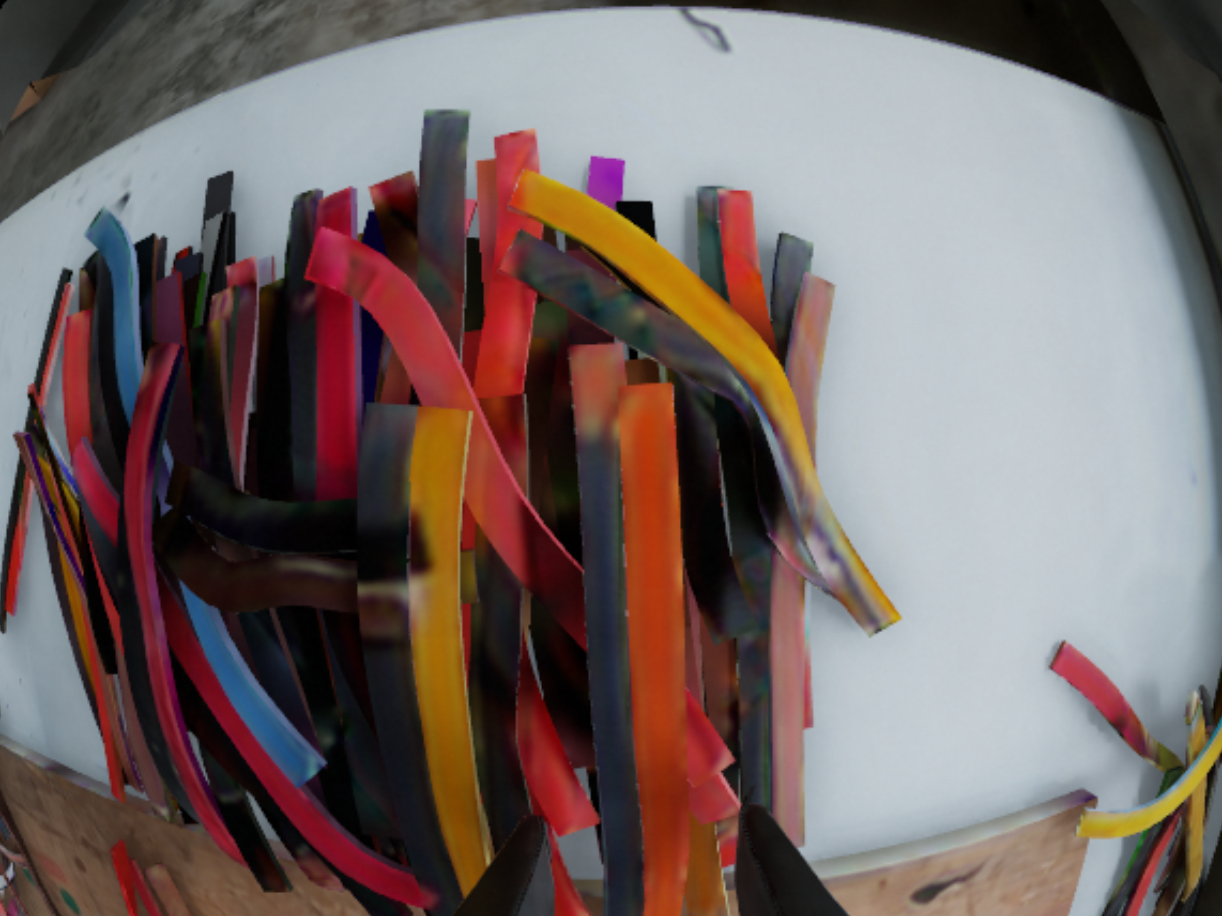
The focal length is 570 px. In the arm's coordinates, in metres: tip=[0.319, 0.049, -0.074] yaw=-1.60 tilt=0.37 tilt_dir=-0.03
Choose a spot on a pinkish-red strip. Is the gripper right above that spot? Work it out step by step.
Pinkish-red strip: at (1077, 668)
Spot straight below the gripper: (643, 812)
Gap right in the image ~ 0.125 m
Gap up in the image ~ 0.009 m
Image right, in the arm's axes = (cos(yaw), sin(yaw)) = (cos(-1.60), sin(-1.60)) = (-0.029, -1.000)
Image up, in the arm's axes = (-sin(yaw), cos(yaw)) = (1.000, -0.029)
Move = gap right * image right + gap up * image up = 0.125 * (-0.029, -1.000) + 0.009 * (1.000, -0.029) = (0.005, -0.125) m
Goal = tip + move = (0.319, 0.049) + (0.005, -0.125) = (0.324, -0.076) m
Distance to move = sqrt(0.005**2 + (-0.125)**2) = 0.125 m
Lined up (within 0.02 m)? 0.125 >= 0.02, so no
